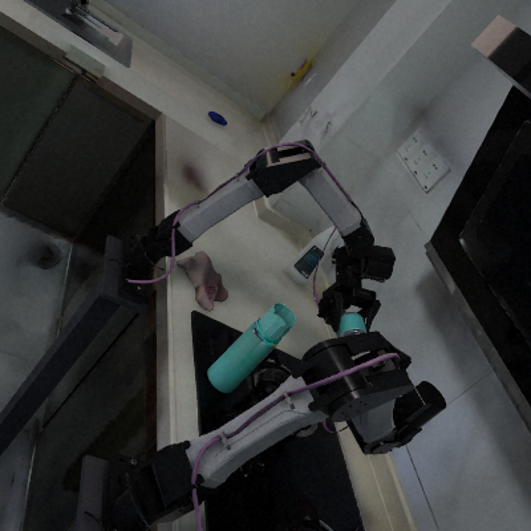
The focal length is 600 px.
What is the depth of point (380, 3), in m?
2.51
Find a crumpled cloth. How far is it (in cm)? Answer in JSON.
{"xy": [203, 278], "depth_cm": 152.3}
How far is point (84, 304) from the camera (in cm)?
140.5
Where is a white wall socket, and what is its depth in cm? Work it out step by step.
Location: (418, 144)
Endpoints: (410, 171), (436, 150)
Size in pixels = √((436 - 410)² + (171 - 150)²) = 33 px
Real size ≈ 9.8 cm
Depth = focal length × real size / size in pixels = 600 × 9.8 / 33 = 178.2 cm
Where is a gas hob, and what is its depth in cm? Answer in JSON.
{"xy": [266, 381], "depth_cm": 129.8}
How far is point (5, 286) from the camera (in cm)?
222.2
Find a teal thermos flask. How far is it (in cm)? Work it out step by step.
Location: (234, 373)
Endpoints: (213, 386), (290, 309)
Size in pixels = √((290 - 213)² + (386 - 309)²) = 109 px
Real size ≈ 23.1 cm
Depth = focal length × real size / size in pixels = 600 × 23.1 / 109 = 127.2 cm
